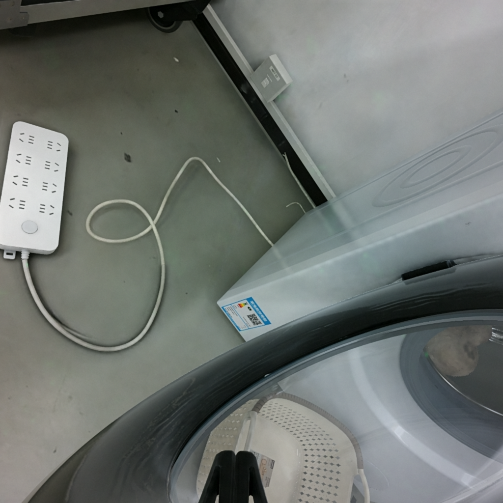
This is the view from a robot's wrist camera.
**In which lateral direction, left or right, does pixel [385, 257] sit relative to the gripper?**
right

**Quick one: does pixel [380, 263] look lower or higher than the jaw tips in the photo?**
higher

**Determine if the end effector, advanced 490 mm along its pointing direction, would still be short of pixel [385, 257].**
no

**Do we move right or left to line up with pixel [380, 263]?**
right

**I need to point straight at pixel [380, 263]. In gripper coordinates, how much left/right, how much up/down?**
right 177 mm / down 77 mm

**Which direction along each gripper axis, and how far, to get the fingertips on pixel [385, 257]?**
right 180 mm / down 66 mm / forward 383 mm

